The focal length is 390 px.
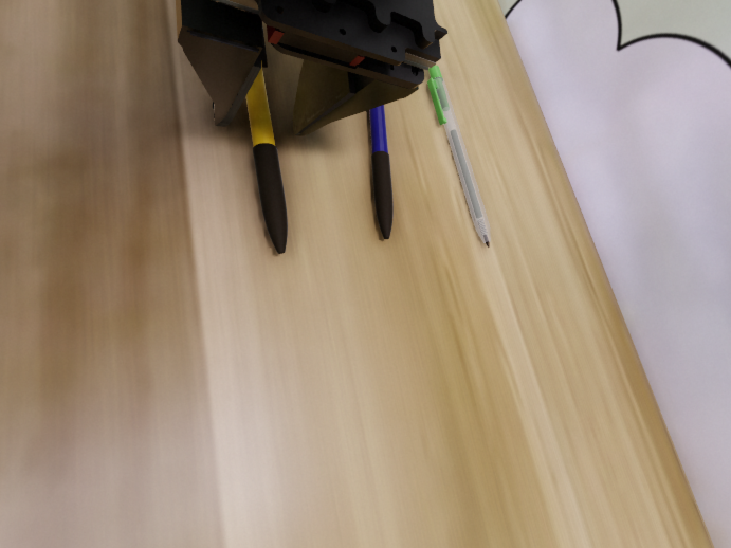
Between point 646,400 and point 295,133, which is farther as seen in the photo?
point 646,400

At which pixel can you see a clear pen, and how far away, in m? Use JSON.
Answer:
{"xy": [479, 220], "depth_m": 0.256}

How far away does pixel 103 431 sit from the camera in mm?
164

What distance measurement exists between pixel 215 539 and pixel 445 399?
108 millimetres

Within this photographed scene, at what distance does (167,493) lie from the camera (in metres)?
0.165

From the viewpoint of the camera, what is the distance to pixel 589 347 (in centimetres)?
27.7

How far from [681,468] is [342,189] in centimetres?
34.6

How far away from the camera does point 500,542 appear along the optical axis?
0.667 ft

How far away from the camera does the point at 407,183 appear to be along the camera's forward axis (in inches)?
9.87

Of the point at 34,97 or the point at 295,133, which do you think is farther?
the point at 295,133

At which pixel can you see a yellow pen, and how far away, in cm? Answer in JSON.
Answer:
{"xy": [277, 207], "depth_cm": 19.9}

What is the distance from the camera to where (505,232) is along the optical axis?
0.906 ft

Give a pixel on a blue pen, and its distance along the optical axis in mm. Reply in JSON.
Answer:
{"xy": [380, 140], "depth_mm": 239}

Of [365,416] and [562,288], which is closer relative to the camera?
[365,416]

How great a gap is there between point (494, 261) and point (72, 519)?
0.723ft

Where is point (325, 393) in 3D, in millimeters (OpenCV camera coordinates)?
(-9, 50, 193)

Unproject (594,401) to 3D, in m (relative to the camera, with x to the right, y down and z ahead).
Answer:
(0.173, 0.092, 0.261)

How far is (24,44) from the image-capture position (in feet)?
0.625

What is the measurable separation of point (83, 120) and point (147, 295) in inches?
3.01

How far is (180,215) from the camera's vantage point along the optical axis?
19.3 cm
